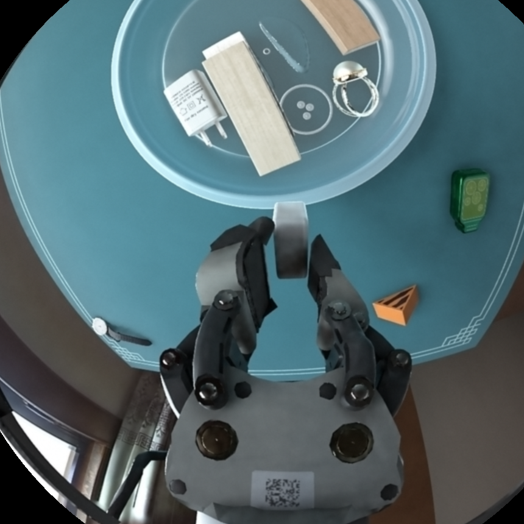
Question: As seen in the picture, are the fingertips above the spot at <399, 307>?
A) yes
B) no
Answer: A) yes

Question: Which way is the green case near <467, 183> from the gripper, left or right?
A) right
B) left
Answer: A) right

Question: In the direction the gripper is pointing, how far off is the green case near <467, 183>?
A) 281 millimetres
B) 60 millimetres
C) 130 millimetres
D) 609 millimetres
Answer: B) 60 millimetres

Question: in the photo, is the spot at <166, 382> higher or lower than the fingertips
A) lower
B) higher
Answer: A) lower

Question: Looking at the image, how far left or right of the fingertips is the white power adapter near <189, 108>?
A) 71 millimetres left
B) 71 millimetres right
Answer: A) 71 millimetres left

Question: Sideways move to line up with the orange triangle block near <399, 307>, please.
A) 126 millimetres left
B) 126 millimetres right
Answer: B) 126 millimetres right

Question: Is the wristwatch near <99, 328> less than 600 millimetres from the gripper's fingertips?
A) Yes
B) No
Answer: A) Yes

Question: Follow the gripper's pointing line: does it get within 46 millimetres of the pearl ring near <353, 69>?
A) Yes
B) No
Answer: B) No

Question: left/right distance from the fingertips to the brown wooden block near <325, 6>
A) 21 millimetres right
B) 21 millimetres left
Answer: A) 21 millimetres right

